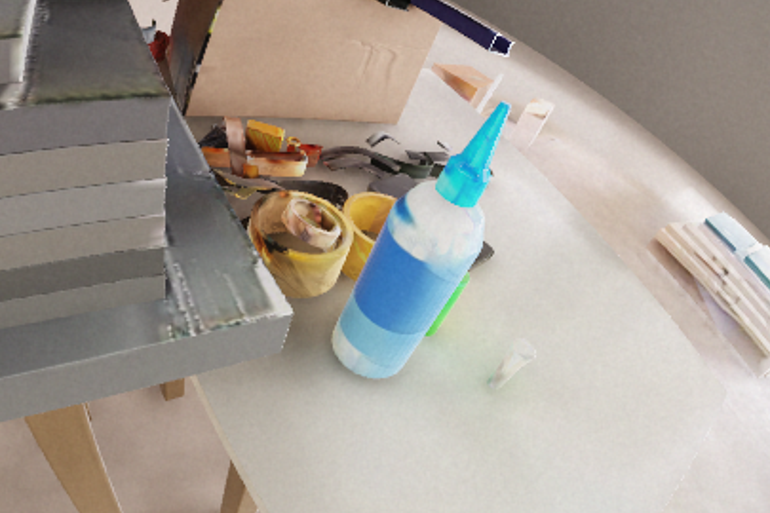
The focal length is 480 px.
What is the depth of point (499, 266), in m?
0.521
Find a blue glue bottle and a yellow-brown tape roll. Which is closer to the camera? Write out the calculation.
Blue glue bottle: pixel (364, 341), depth: about 32.1 cm
Yellow-brown tape roll: pixel (310, 219), depth: about 40.5 cm
Comparison: 32.1 < 40.5
Closer: blue glue bottle
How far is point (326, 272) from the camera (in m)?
0.369
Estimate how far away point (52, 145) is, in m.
0.130
